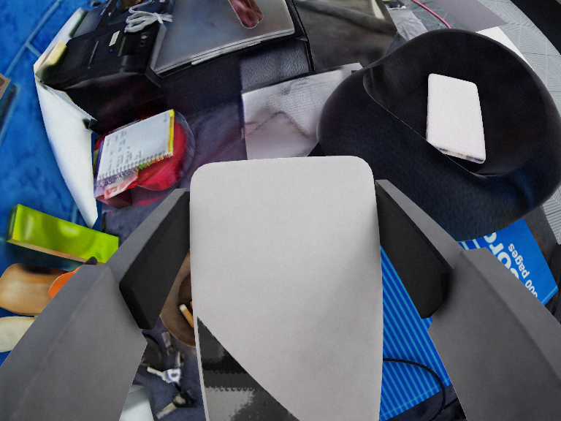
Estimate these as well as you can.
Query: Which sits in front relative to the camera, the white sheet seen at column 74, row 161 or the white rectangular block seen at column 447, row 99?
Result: the white rectangular block
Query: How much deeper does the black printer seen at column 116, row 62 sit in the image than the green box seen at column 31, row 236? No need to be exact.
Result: The black printer seen at column 116, row 62 is 0.06 m farther back.
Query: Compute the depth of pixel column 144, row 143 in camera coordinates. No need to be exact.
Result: About 0.34 m from the camera.
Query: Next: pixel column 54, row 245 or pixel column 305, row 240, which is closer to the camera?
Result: Looks like pixel column 305, row 240.
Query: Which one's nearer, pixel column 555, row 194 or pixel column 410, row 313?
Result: Pixel column 410, row 313 is the nearer one.
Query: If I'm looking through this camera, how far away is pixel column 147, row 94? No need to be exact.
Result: That's 0.33 m.
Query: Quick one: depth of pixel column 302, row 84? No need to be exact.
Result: Around 0.36 m.
